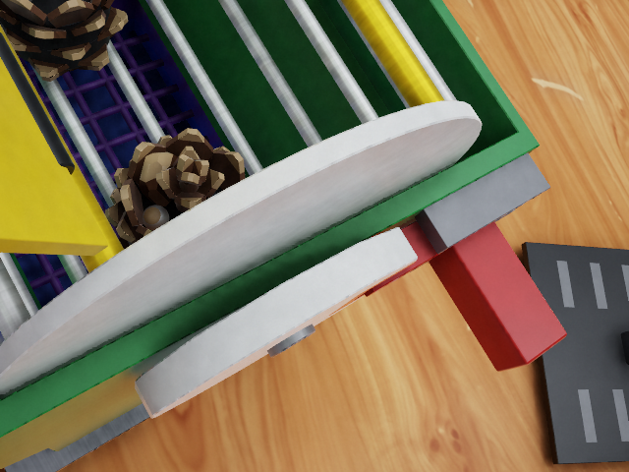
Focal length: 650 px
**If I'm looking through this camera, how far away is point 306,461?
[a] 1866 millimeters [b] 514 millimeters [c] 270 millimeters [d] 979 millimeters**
[c] 270 millimeters

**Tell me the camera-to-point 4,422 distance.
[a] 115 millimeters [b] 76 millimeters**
[a] 115 millimeters

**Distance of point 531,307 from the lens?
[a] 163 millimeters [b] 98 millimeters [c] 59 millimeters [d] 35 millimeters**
[a] 163 millimeters

